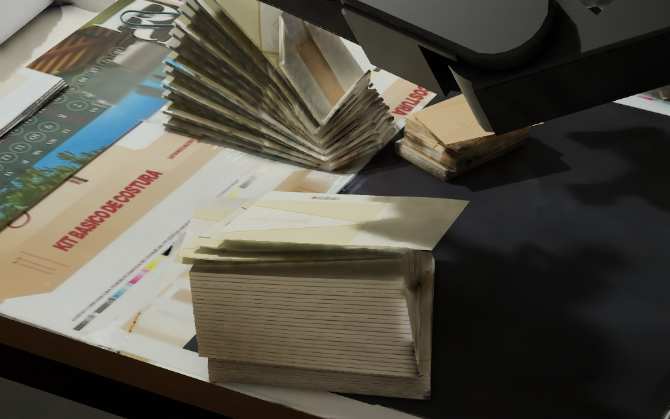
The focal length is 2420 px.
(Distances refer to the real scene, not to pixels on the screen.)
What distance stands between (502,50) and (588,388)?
1.138 feet

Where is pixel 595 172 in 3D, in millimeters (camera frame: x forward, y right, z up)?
(2246, 242, 34)

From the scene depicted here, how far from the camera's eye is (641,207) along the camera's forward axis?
2193mm

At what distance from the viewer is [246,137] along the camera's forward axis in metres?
2.256

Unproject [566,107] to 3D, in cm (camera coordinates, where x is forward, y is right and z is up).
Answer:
(177.3, 17.0, 7.5)

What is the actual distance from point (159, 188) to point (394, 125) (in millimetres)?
236

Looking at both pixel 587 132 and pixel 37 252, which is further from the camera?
pixel 587 132

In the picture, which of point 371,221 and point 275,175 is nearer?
point 371,221

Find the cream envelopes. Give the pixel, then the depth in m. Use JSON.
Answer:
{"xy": [284, 207], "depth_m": 2.031}

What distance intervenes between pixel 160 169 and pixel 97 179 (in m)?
0.060

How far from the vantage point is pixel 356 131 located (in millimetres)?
2234

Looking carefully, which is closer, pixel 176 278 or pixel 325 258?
pixel 325 258

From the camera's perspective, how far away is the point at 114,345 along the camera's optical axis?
6.478ft

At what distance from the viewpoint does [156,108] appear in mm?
2328

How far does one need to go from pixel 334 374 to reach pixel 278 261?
105mm

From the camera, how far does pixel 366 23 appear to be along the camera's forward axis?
1.801 metres

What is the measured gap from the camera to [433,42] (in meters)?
1.757

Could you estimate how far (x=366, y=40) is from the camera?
183.2cm
